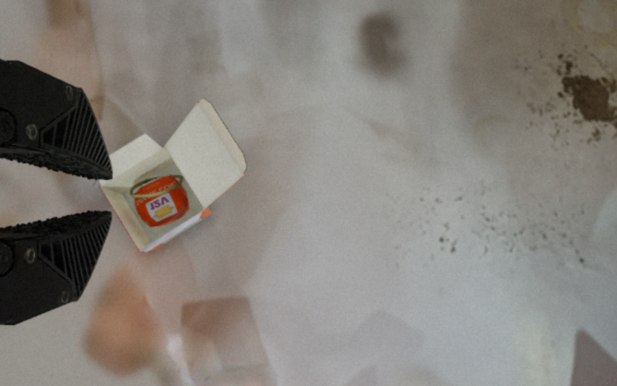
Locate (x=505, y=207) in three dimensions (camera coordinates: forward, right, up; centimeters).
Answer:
(33.6, 14.5, -1.1)

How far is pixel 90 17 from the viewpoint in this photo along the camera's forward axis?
31.3 cm

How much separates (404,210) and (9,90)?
267mm

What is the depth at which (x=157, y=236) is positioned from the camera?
0.30 m

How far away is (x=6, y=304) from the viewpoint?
4.34 inches

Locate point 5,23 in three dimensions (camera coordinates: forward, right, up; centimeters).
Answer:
(30.4, -22.9, 12.8)

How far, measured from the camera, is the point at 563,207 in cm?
34.2

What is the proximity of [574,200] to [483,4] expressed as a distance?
0.540 ft

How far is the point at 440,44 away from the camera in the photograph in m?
0.34

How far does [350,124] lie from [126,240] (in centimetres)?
18.6

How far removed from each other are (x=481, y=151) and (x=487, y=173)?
16mm

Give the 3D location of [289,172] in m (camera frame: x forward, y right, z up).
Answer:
(0.319, -0.016, 0.015)

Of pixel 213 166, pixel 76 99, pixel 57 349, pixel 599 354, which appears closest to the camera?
pixel 76 99

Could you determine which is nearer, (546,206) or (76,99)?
(76,99)

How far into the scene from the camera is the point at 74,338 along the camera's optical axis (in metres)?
0.29

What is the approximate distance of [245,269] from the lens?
30.8cm

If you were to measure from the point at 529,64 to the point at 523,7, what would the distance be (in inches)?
1.77

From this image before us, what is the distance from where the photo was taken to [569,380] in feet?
1.08

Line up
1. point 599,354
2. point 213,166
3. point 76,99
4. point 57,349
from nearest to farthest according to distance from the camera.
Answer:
point 76,99
point 213,166
point 57,349
point 599,354

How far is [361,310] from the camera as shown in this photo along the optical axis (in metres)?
0.32

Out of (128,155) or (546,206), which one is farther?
(546,206)

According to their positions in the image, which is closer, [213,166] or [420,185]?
[213,166]

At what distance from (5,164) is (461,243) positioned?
0.34m
